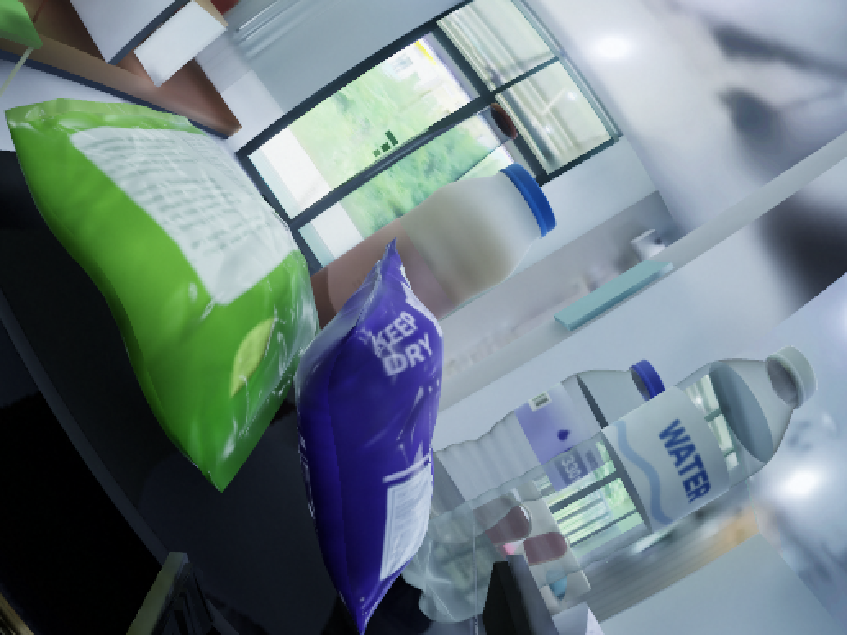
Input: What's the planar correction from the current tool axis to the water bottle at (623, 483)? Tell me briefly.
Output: Go 12.2 cm to the right and 3.6 cm down.
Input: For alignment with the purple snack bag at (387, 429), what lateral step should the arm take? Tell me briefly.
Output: Estimate: 1.2 cm to the right.
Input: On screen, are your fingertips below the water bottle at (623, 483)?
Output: Yes.
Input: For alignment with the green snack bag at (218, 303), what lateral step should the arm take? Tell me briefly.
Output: Estimate: 3.5 cm to the left.
